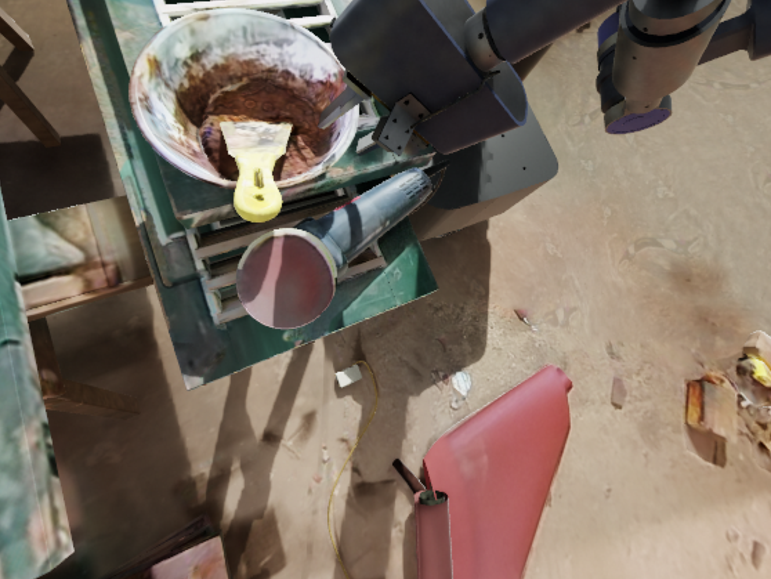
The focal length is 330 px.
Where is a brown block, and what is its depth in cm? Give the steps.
Position in the image: (699, 398)
Endpoints: (704, 436), (710, 382)
Apparent size = sqrt((710 - 704)^2 + (436 - 382)^2) = 54 px
Physical size ≈ 24.1 cm
Depth = focal length * physical size / apparent size = 330 * 24.1 / 54 = 147.3 cm
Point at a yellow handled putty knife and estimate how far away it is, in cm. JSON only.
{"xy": [259, 148], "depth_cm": 35.5}
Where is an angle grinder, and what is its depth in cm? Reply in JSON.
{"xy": [272, 275], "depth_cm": 30.6}
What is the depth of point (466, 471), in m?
1.127
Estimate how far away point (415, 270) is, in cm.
46.5
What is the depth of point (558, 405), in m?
1.303
